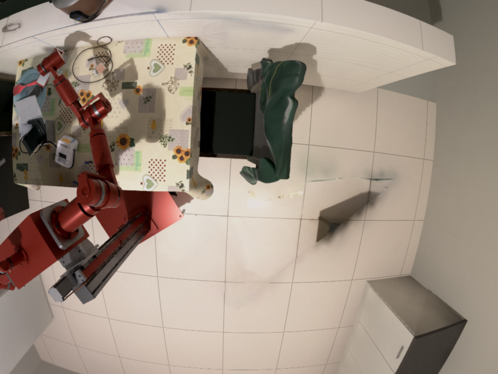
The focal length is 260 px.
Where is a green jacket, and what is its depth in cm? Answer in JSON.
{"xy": [280, 121], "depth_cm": 85.0}
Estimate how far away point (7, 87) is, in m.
1.046
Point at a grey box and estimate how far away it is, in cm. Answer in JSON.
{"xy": [23, 108], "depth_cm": 82.4}
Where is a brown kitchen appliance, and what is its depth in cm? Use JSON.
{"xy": [83, 12], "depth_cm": 61.7}
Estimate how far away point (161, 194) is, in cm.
157.8
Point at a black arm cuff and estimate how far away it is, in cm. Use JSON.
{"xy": [39, 130], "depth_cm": 88.9}
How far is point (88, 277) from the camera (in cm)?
83.7
